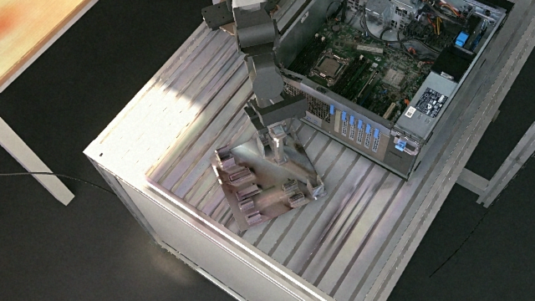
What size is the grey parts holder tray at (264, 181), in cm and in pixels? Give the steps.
Real span ≈ 22.1 cm
Edges: (224, 192), (308, 156)
Span in the image = √((308 - 224)² + (192 - 156)²) = 91 px
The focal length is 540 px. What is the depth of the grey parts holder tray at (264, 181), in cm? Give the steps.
Distance from the camera = focal length · real span / span in the image = 540 · 22.1 / 91 = 131.1 cm
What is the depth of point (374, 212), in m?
1.24
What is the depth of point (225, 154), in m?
1.32
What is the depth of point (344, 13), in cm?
148.8
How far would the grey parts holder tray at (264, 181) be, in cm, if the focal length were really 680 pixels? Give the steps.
Distance from the camera = focal length · real span / span in the image = 680 · 22.1 / 91 = 165.1 cm
